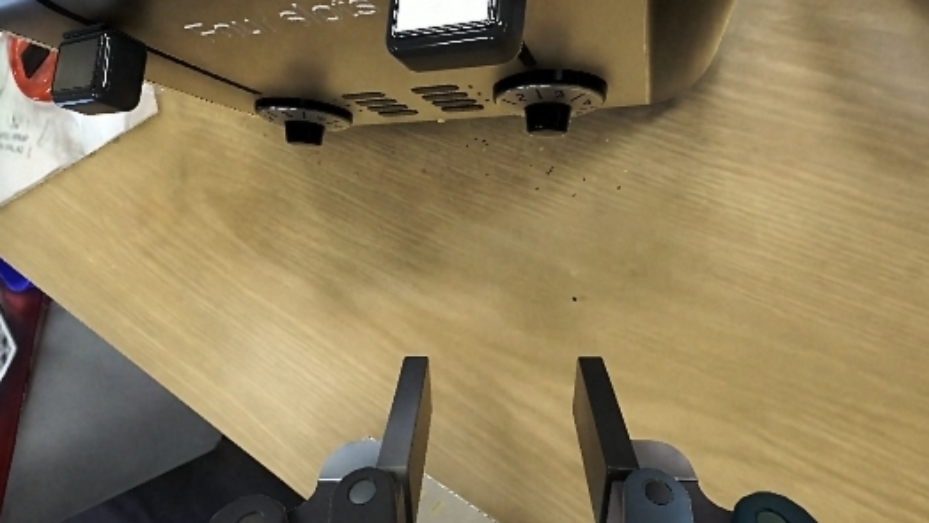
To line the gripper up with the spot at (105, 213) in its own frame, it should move 344 mm left and 41 mm down.
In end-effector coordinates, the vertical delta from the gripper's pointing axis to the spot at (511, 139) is 44 mm up.
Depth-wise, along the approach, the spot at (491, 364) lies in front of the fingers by 107 mm.
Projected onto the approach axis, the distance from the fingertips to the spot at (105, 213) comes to 263 mm.
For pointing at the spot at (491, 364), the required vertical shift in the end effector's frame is down.
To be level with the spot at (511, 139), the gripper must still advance 155 mm.
